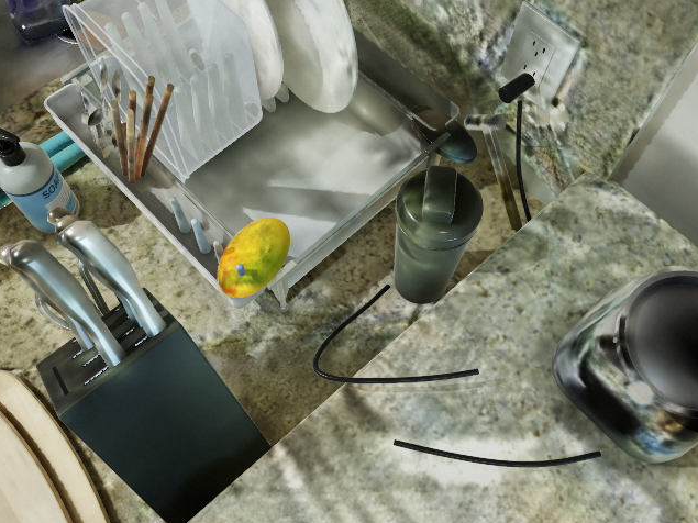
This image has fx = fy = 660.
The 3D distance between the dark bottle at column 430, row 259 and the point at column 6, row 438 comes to 51 cm.
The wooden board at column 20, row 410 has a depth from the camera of 76 cm.
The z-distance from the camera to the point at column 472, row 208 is 67 cm.
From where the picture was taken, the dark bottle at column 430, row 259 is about 71 cm away.
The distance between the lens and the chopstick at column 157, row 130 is 72 cm.
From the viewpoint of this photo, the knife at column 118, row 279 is 55 cm away.
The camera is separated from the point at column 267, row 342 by 82 cm.
